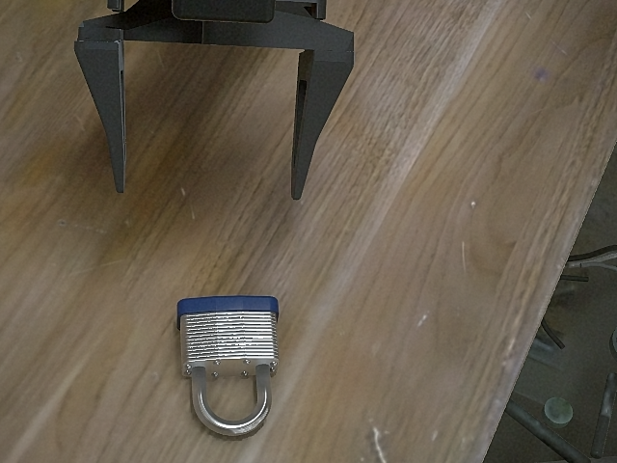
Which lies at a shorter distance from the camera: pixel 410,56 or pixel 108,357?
pixel 108,357
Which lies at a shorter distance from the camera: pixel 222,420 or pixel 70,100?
pixel 222,420
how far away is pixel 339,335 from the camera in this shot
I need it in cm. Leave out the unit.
68.9
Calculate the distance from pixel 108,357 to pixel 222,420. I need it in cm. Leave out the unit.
7.6
